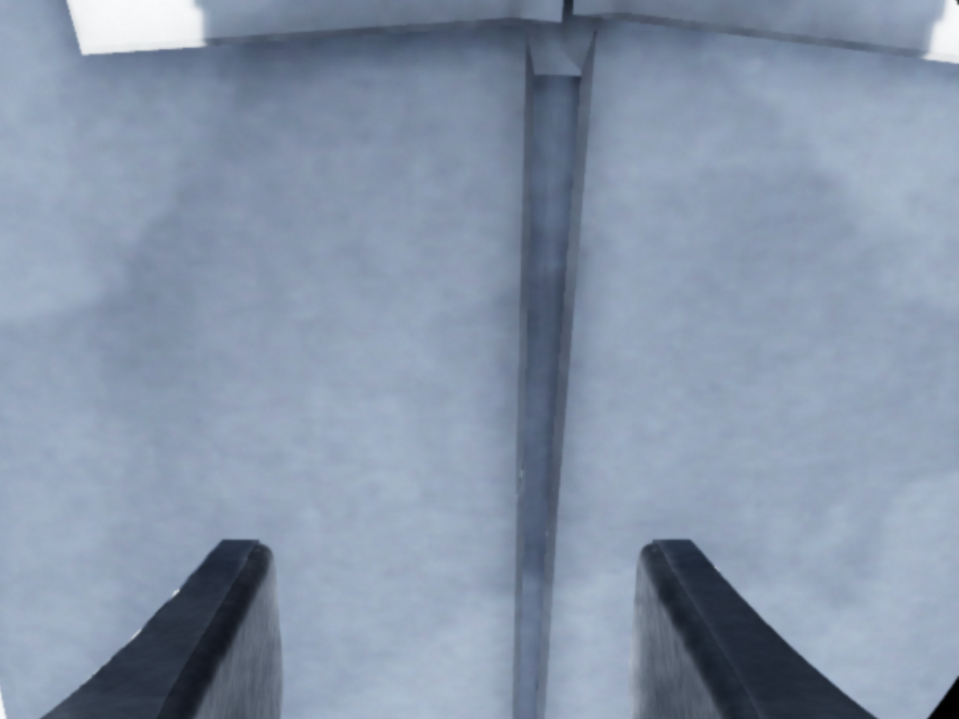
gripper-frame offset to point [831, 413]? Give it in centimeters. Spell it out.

five centimetres right, then one centimetre up, then three centimetres forward

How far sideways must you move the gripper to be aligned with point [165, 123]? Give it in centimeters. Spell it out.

four centimetres left

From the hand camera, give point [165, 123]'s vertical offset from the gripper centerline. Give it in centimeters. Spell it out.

five centimetres up

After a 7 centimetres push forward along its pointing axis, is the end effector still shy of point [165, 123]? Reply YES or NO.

NO

